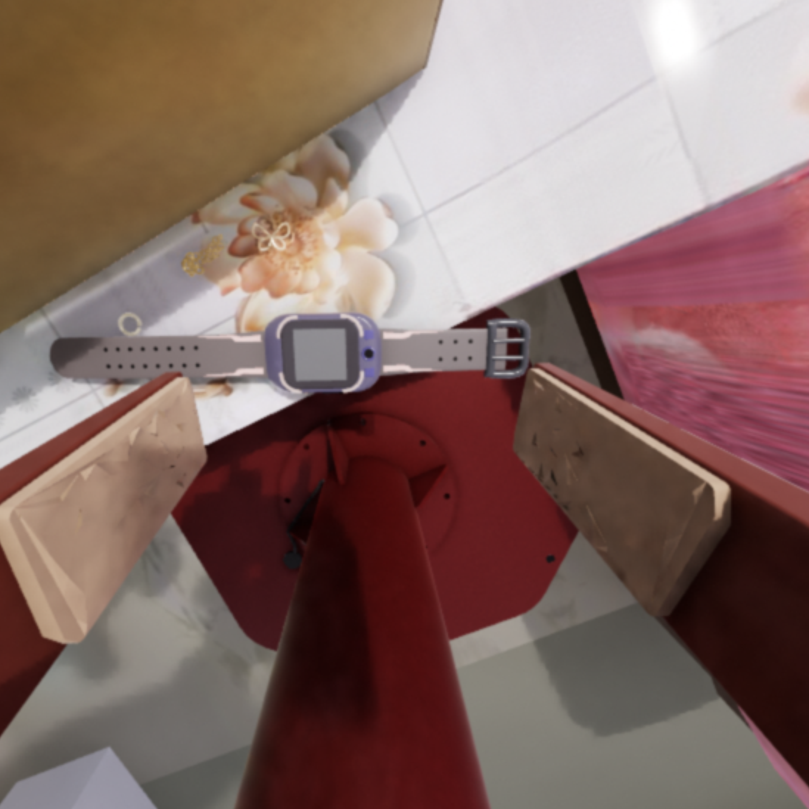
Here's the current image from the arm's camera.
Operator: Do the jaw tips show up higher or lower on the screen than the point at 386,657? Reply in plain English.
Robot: The jaw tips are higher in the picture.
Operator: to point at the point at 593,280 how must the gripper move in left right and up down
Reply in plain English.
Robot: Translate 26.0 centimeters right and 0.8 centimeters up.
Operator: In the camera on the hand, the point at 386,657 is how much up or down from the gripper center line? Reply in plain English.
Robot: The point at 386,657 is 17.8 centimeters down.
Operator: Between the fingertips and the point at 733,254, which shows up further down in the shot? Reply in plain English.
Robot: The fingertips are further down in the shot.
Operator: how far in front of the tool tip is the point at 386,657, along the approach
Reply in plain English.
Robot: Approx. 4.1 centimeters.
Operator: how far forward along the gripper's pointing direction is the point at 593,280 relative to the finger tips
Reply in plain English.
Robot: Roughly 27.4 centimeters.
